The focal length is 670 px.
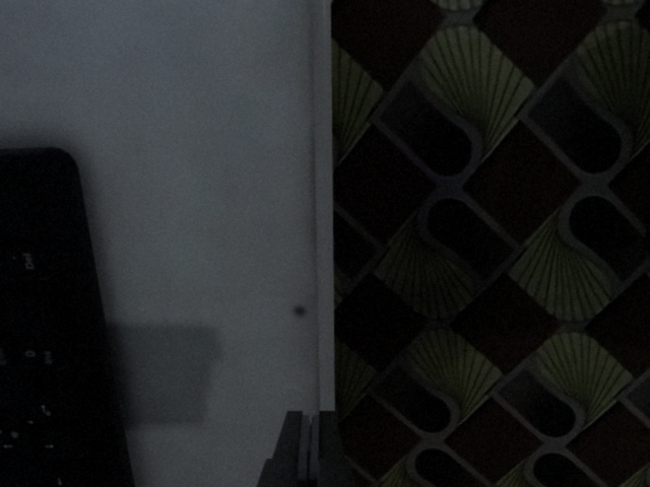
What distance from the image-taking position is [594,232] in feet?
3.828

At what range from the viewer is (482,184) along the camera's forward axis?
1.147 meters

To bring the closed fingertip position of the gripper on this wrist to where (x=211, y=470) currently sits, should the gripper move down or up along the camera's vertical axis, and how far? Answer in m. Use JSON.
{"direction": "down", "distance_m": 0.044}

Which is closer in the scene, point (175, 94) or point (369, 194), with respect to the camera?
point (175, 94)

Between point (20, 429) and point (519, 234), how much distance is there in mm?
1025

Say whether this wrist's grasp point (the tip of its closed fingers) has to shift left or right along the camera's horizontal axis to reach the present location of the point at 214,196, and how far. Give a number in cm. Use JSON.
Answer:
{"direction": "left", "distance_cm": 3.6}

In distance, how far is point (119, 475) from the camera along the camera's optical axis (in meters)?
0.285

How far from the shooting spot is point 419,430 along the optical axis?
136.1cm

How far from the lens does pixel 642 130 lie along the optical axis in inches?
42.97

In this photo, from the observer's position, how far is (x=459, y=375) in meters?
1.302

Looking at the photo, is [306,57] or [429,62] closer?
[306,57]

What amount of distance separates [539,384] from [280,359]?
1.136 metres

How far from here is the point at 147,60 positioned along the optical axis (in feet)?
0.746

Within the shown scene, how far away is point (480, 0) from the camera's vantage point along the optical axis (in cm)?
103.2

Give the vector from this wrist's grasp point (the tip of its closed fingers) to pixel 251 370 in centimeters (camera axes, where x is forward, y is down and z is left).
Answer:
(7.9, -0.5, 2.6)

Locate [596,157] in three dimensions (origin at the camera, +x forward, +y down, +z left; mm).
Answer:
(1115, -143, -452)

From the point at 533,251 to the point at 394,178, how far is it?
28.3cm

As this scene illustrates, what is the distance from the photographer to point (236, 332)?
26.7 cm

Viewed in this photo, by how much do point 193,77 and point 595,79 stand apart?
38.75 inches

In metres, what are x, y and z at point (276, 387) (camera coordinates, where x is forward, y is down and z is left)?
(0.276, 0.059, 0.020)

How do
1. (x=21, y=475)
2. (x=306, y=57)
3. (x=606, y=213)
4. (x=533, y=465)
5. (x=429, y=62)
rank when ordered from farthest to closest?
(x=533, y=465), (x=606, y=213), (x=429, y=62), (x=21, y=475), (x=306, y=57)

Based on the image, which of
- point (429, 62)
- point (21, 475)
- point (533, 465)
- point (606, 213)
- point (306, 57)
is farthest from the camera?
point (533, 465)

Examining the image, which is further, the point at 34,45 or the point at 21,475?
the point at 21,475

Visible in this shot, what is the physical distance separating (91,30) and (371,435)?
4.112 ft

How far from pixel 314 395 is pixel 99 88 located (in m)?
0.145

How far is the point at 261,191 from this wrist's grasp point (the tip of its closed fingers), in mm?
92

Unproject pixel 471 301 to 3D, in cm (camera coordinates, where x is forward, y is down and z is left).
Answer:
(123.7, 10.8, -27.1)
